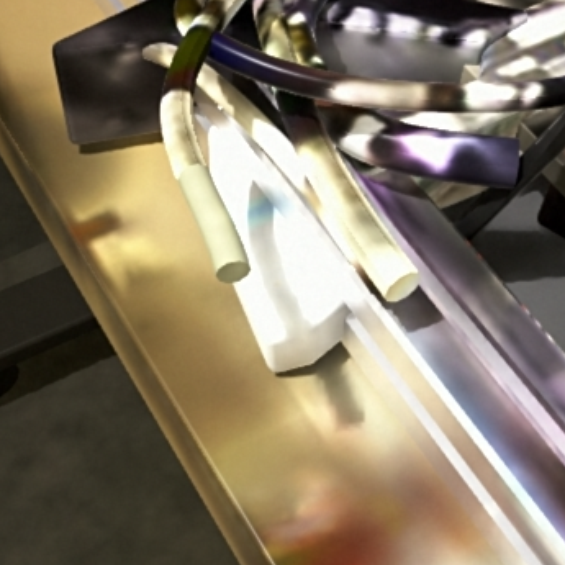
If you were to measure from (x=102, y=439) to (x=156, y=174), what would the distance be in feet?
2.94

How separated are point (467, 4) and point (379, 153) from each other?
0.295 ft

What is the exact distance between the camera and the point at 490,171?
1.087 feet

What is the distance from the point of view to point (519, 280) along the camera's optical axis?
1.245 feet

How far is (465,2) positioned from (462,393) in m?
0.16

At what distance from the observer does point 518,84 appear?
1.056ft

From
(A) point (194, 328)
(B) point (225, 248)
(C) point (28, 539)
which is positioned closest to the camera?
(B) point (225, 248)

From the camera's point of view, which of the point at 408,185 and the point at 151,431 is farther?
the point at 151,431

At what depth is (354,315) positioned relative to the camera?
35.4 cm

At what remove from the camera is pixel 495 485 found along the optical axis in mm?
301

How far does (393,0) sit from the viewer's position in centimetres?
39.1

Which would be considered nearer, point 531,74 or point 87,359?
point 531,74

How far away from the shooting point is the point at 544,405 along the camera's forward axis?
0.31 meters

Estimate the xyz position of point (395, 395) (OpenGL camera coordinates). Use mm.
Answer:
(35, -35, -341)

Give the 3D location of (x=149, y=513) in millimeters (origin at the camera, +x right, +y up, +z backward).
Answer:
(-140, -246, -1215)

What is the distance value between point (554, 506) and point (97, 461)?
1.01 m

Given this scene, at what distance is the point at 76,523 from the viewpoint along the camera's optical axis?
1208 millimetres

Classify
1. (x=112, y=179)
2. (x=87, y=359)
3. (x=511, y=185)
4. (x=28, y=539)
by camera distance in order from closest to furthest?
1. (x=511, y=185)
2. (x=112, y=179)
3. (x=28, y=539)
4. (x=87, y=359)

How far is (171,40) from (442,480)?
174mm

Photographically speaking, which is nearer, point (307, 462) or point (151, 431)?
point (307, 462)

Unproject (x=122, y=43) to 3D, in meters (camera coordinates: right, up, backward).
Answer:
(-0.054, 0.081, -0.379)

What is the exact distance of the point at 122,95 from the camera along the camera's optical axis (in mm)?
398

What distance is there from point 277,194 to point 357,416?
7.6 centimetres
